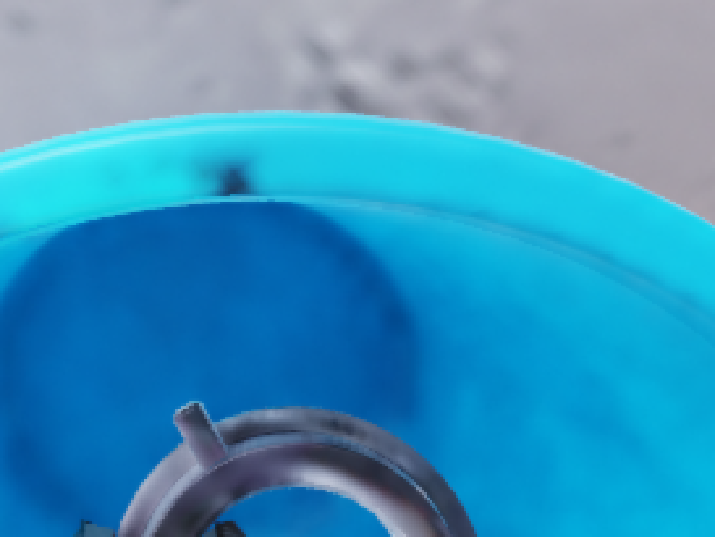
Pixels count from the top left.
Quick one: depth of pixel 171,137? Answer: 8.4 cm
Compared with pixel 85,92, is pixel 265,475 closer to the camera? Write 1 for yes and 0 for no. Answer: 1
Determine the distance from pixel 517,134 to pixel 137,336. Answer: 8.5 cm
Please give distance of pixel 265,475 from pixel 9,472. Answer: 9.2 cm
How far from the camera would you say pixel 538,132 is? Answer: 20.9 cm
